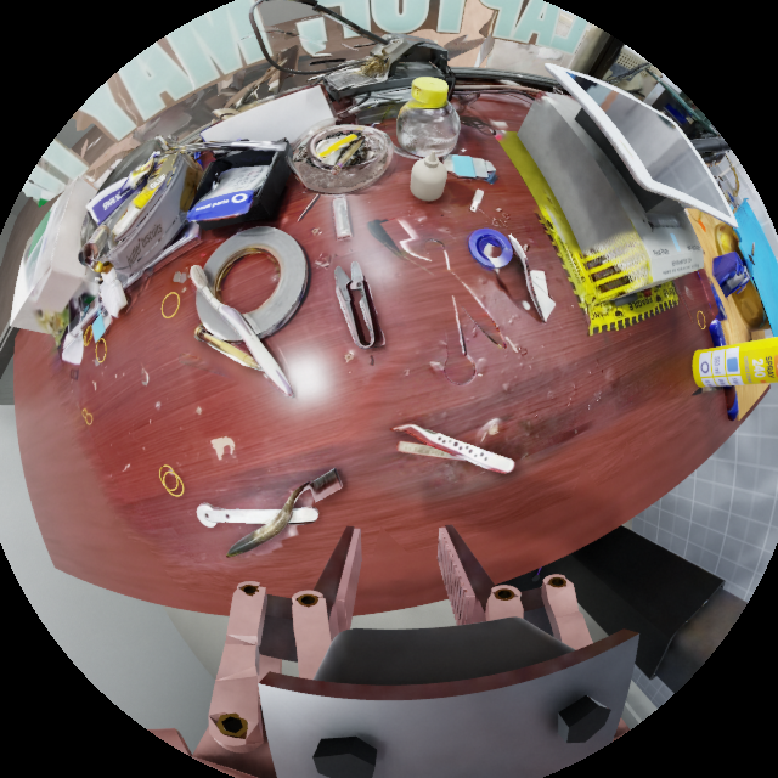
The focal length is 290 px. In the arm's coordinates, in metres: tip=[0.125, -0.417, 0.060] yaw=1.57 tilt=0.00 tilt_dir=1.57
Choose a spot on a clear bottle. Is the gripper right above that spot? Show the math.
Clear bottle: at (439, 127)
Spot straight below the gripper: (394, 471)
Offset right in the image ≈ 0.053 m
Offset up in the image ≈ 0.379 m
Image right, in the arm's axes = (cos(yaw), sin(yaw)) = (cos(1.57), sin(1.57)) = (0.001, 1.000)
Image up, in the arm's axes = (-sin(yaw), cos(yaw)) = (-1.000, 0.001)
Move = offset right × image right + offset up × image up = 0.053 × (0.001, 1.000) + 0.379 × (-1.000, 0.001) = (-0.379, 0.053) m
Target = tip + move = (0.125, -0.417) + (-0.379, 0.053) = (-0.254, -0.364) m
Length of the move = √((-0.379)² + 0.053²) = 0.383 m
Lined up (within 0.02 m)? 0.383 ≥ 0.02, so no
